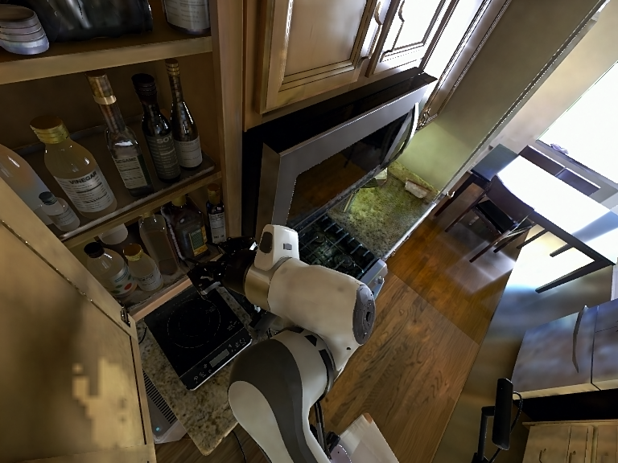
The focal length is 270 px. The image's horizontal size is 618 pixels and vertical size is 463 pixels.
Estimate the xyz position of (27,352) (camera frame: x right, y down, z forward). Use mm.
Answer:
(-275, 118, 262)

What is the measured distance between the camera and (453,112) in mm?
1615

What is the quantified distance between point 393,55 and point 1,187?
2.772 ft

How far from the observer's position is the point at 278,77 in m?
0.474

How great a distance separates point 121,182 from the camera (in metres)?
0.518

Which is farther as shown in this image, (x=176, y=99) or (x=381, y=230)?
(x=381, y=230)

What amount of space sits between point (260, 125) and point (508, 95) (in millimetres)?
1516

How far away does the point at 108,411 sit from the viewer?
15.52 inches

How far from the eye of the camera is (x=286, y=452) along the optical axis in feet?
0.912

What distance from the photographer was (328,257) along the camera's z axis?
1.545 m

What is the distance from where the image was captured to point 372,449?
1.041 m

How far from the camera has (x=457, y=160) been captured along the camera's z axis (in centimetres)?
173.8

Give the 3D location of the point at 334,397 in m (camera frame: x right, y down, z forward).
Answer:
(0.181, 1.185, 1.913)

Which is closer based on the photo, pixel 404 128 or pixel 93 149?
pixel 93 149

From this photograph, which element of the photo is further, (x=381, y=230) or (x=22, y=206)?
(x=381, y=230)

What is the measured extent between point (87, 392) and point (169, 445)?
1713 mm

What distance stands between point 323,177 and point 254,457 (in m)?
1.817
